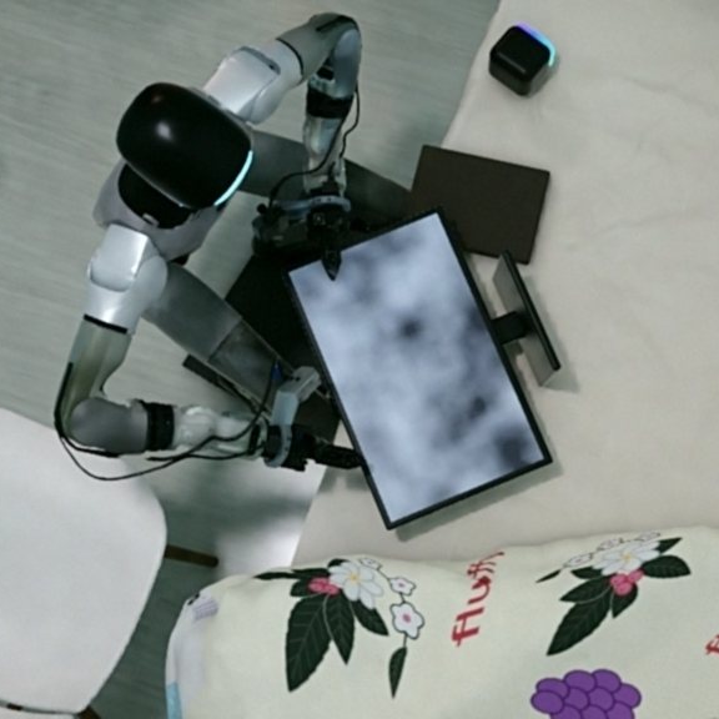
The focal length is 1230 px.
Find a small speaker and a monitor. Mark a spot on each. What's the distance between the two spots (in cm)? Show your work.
Small speaker: at (524, 46), depth ≈ 183.8 cm
Monitor: at (377, 337), depth ≈ 172.8 cm
Offset in the image plane ≈ 49.0 cm
Depth offset = 183.8 - 172.8 = 11.0 cm
Distance = √(offset in the image plane² + depth offset²) = √(49.0² + 11.0²) = 50.2 cm
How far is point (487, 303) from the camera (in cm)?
183.9
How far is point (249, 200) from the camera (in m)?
2.371
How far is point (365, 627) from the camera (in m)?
1.660
